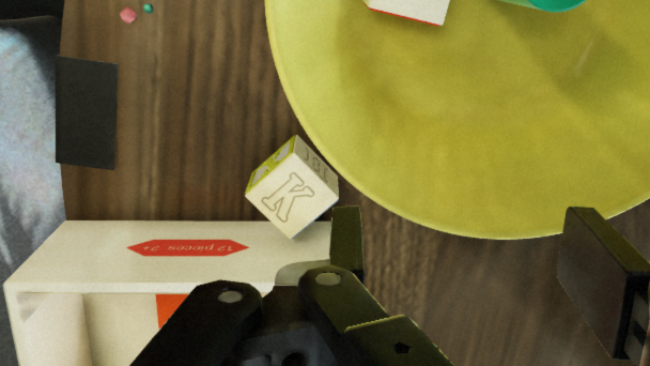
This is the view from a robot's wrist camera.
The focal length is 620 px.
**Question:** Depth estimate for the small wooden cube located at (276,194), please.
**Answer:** 10.5 inches

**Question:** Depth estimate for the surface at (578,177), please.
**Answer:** 9.6 inches

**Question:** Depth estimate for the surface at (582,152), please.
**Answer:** 9.9 inches

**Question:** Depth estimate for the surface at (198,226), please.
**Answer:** 11.6 inches

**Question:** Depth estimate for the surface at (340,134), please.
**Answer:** 9.1 inches

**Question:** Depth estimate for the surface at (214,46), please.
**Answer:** 10.8 inches

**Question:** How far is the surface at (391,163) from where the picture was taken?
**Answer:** 9.6 inches

